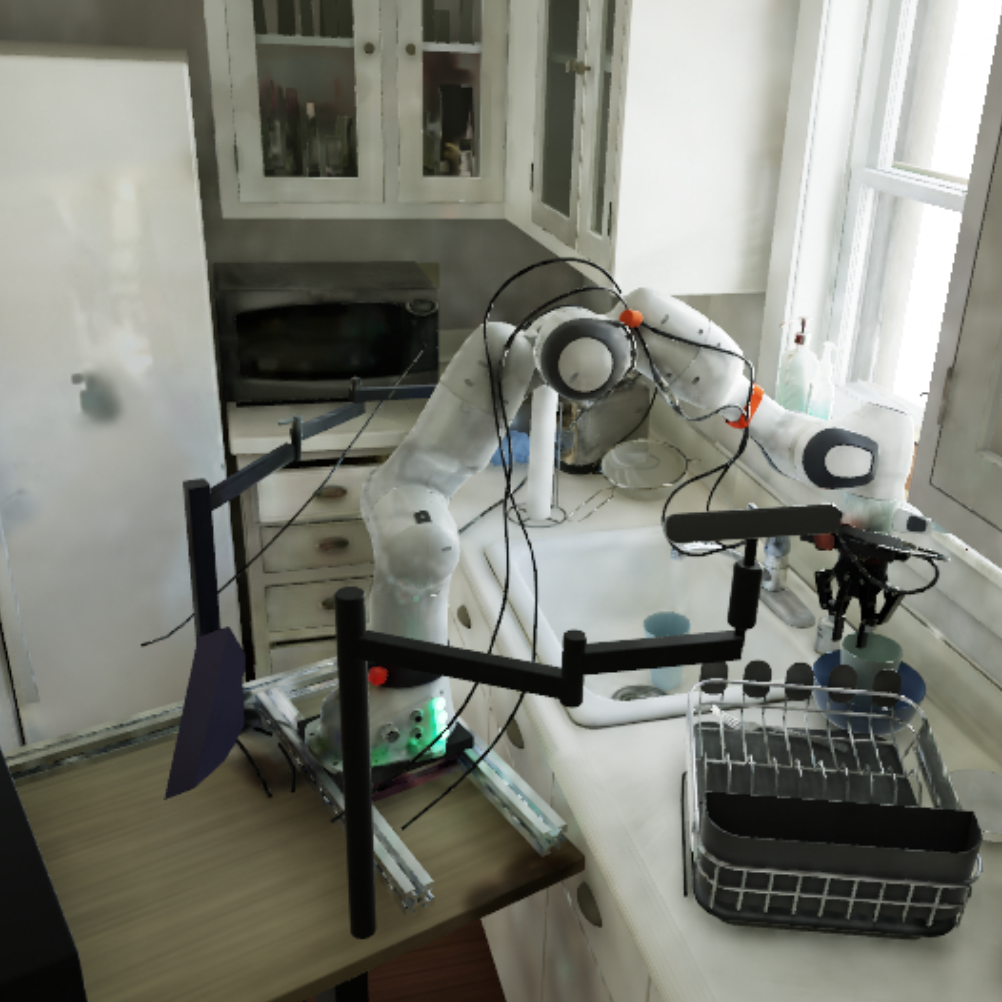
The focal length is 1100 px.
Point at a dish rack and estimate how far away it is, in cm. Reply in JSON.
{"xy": [882, 684], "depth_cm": 154.5}
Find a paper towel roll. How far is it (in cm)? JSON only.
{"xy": [538, 486], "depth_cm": 223.4}
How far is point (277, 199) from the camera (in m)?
2.668
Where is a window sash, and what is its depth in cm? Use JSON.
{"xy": [850, 277], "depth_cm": 205.2}
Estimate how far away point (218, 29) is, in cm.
248.1
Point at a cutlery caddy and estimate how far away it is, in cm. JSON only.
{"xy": [757, 827], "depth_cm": 126.1}
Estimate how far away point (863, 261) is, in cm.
208.0
